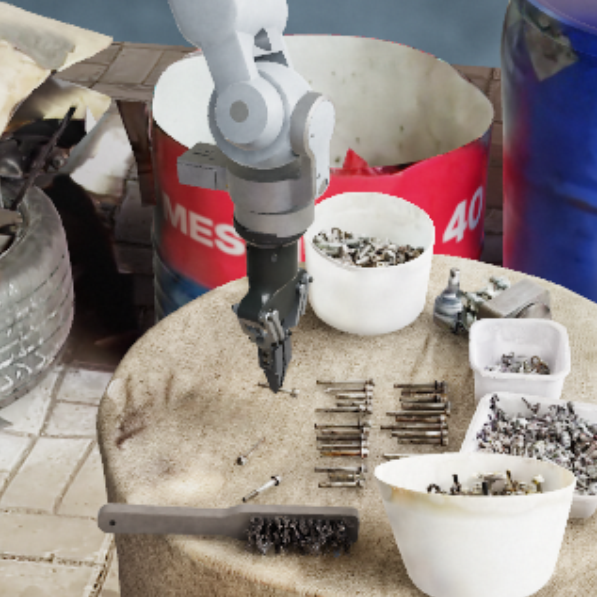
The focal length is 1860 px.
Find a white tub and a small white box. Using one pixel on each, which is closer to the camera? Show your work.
White tub: pixel (435, 532), depth ≈ 157.7 cm
Small white box: pixel (548, 345), depth ≈ 189.5 cm
Depths: 157.7 < 189.5
Closer to the camera: white tub
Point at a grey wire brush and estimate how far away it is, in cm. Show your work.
Position in the image: (336, 522)
Opposite edges: (97, 523), (359, 532)
Span in the image = √((359 − 97)² + (532 − 523)²) = 262 px
Physical span ≈ 23.4 cm
Distance from the camera = focal length × physical span / span in the image = 1860 × 23.4 / 262 = 166.1 cm
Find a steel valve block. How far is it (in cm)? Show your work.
Position in the image: (532, 296)
Opposite edges: (463, 305), (549, 291)
Span in the image = √((549 − 463)² + (305 − 291)²) = 87 px
Physical span ≈ 9.1 cm
Distance from the camera = focal length × physical span / span in the image = 1860 × 9.1 / 87 = 194.6 cm
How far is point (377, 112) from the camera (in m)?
3.42
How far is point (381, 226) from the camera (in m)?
2.05
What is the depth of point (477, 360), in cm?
189.0
